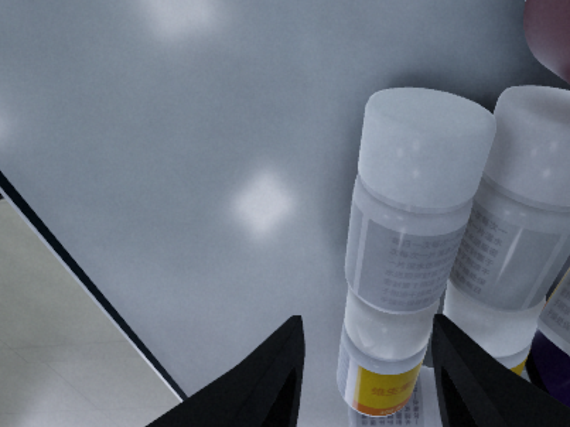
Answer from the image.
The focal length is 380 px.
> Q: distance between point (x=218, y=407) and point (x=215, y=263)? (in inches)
3.0in.
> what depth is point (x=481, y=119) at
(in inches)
2.9in.
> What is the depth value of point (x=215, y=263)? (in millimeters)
140mm.
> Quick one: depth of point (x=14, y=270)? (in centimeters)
132.9cm.
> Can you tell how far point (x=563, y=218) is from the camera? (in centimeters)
7.1cm.
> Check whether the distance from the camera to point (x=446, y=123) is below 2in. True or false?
False.
